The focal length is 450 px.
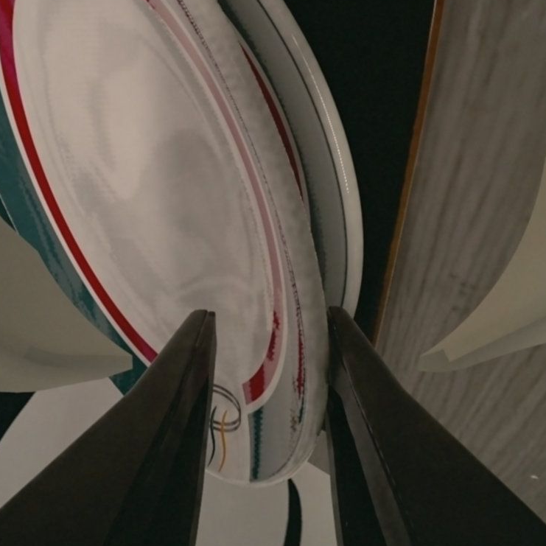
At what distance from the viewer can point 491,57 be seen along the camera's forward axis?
0.341 feet

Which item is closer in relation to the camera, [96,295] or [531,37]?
[531,37]

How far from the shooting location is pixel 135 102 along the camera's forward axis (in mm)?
128

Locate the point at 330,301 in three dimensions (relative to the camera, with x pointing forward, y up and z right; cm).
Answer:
(13.4, -0.8, 1.7)

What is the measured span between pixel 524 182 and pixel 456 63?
0.035 m

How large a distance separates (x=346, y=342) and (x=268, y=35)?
0.070 metres

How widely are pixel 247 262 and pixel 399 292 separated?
0.211 ft

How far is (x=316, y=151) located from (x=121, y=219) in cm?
9.3

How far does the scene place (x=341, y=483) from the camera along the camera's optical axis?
0.093m

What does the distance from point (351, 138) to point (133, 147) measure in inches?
2.69

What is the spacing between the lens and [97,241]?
0.203 metres

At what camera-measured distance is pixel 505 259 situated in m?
0.131

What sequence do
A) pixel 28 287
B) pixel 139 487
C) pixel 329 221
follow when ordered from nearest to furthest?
pixel 28 287, pixel 139 487, pixel 329 221

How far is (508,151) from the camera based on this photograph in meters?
0.114

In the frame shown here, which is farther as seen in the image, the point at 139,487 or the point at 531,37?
the point at 531,37

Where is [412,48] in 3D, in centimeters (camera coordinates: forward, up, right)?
(9.3, 4.8, 3.0)

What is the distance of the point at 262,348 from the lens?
0.131m

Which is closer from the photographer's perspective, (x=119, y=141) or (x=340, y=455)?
(x=340, y=455)

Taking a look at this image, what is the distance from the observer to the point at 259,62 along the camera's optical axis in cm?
11.2

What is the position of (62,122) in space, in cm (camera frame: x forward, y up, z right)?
(17.3, 5.9, -8.2)

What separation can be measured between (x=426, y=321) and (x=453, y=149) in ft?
0.210

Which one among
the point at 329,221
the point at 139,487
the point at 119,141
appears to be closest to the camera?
the point at 139,487

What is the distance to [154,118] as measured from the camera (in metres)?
0.124
